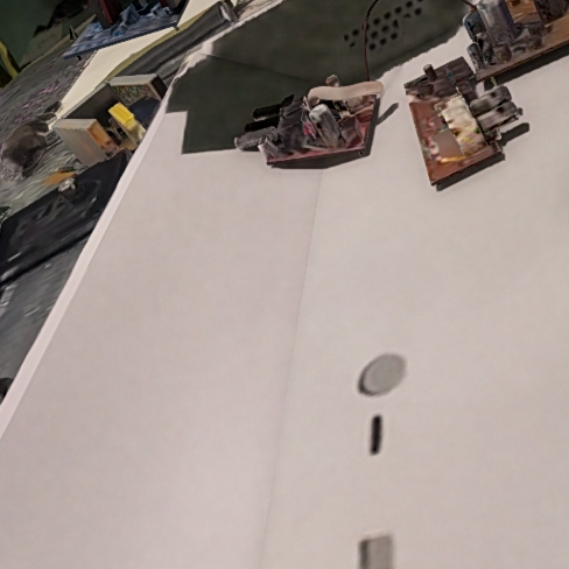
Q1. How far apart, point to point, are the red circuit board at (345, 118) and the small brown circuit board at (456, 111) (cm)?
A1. 8.8 cm

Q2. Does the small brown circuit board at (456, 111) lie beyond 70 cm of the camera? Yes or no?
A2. no

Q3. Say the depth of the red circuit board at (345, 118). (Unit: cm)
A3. 38.3 cm

